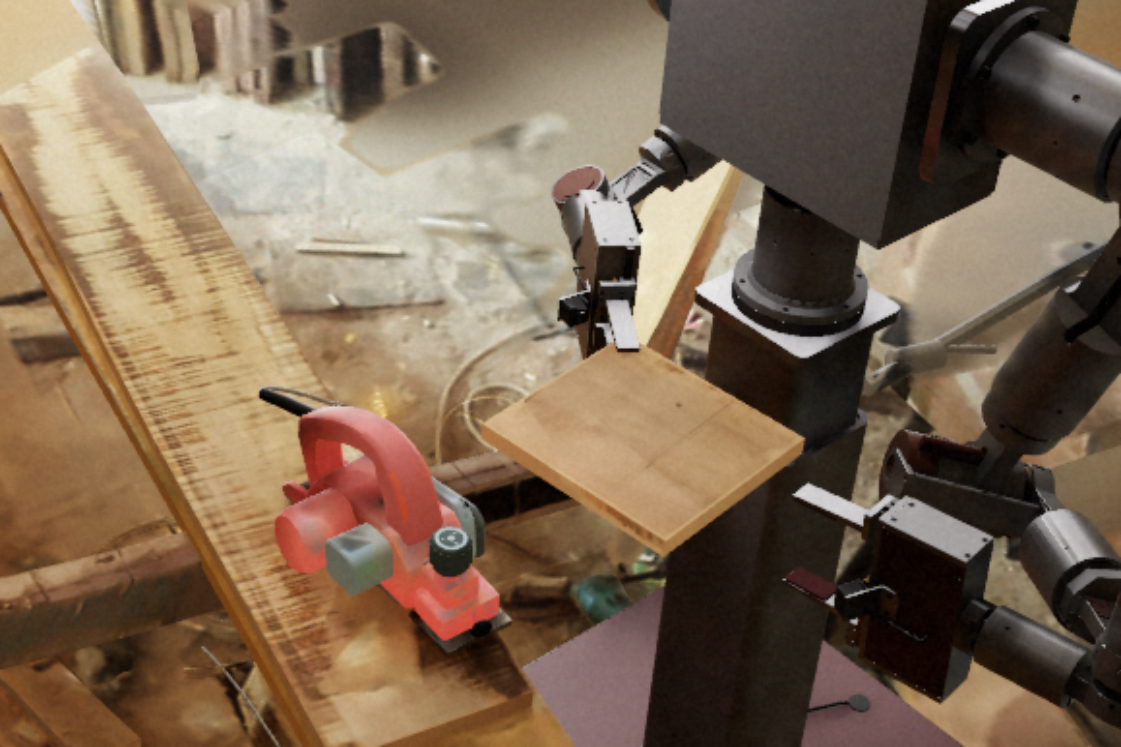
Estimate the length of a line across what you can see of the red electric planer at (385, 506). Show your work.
Actual span: about 14.1 cm
Opposite edges: (340, 586), (418, 450)
Span in pixels = sqrt((418 - 340)^2 + (586 - 450)^2) = 157 px
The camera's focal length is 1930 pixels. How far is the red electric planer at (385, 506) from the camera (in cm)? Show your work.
Distance = focal length * actual span / span in pixels = 1930 * 14.1 / 157 = 173.3 cm
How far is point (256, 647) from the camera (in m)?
1.750
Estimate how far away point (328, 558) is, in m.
1.746
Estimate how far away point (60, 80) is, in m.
2.546
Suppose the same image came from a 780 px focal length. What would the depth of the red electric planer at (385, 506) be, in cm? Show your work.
Distance = focal length * actual span / span in pixels = 780 * 14.1 / 157 = 70.1 cm
